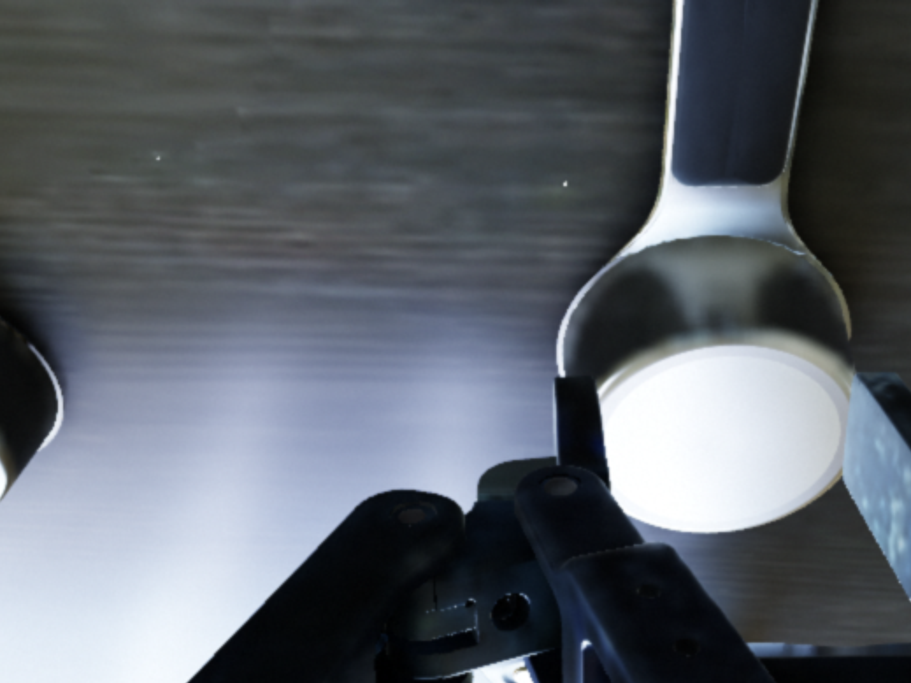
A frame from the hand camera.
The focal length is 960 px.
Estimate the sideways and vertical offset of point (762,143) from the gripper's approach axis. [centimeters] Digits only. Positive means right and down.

[1.3, -4.2]

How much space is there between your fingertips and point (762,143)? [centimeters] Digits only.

6.3

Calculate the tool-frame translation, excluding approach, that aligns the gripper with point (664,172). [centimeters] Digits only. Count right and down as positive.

[-0.6, -3.5]

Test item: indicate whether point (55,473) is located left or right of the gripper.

left

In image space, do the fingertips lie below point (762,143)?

yes

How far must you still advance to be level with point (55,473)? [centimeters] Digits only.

8.7

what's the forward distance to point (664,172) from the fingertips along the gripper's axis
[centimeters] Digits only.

5.0

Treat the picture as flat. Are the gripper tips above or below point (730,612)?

above

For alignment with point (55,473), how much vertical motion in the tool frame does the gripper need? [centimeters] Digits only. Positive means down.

5.9

